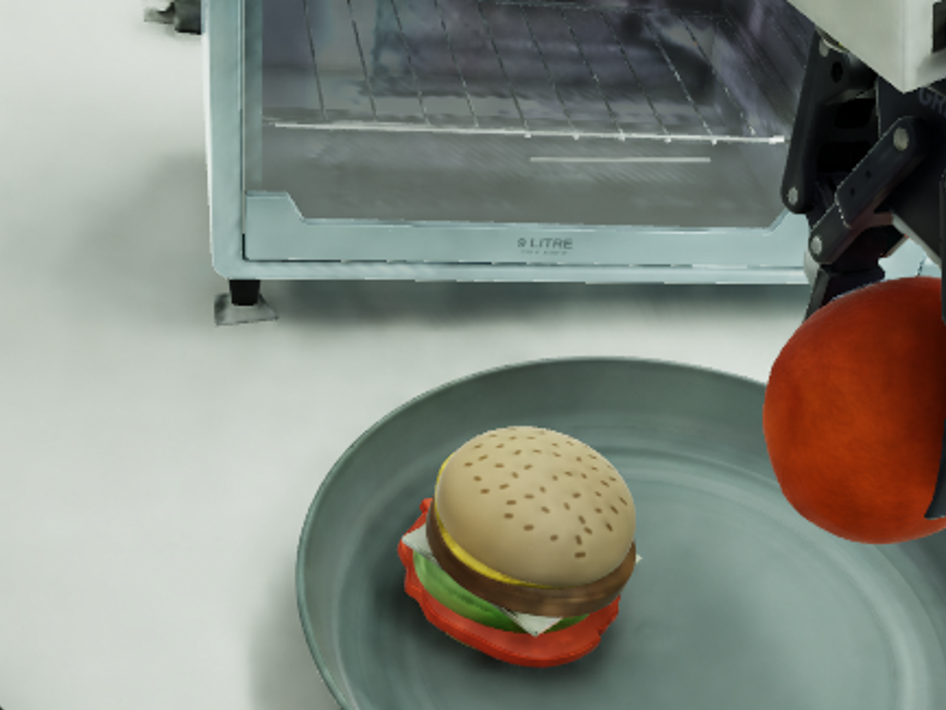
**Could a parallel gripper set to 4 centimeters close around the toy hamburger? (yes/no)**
No

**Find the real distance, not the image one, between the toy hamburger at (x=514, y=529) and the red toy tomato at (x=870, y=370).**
Looks like 13.0 centimeters.

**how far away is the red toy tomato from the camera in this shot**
Estimated at 40.9 centimeters.

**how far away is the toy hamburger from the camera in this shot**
I'd estimate 46.9 centimeters.

